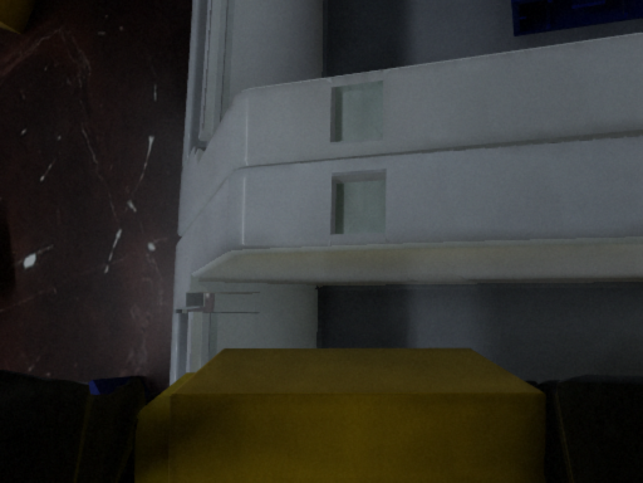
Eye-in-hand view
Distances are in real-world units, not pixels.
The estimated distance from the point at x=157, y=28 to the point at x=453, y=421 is 164 millimeters.
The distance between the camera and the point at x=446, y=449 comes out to 60 millimeters.
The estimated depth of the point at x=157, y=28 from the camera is 184 millimeters.
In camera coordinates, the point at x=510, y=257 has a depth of 76 millimeters.
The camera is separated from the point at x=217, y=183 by 86 millimeters.
